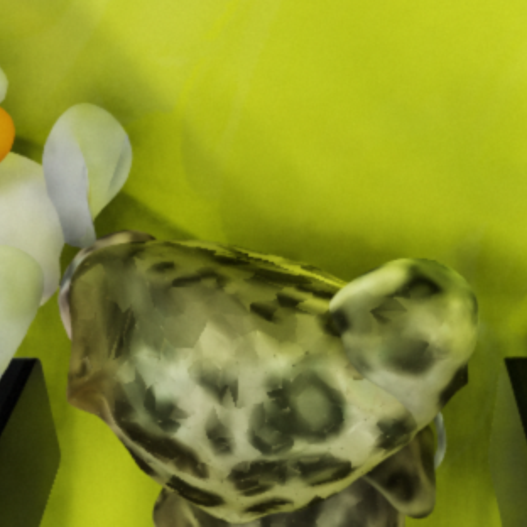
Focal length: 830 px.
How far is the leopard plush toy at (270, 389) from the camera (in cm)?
10.2
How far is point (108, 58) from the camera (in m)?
0.114
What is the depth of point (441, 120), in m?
0.094
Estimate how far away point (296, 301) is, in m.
0.101
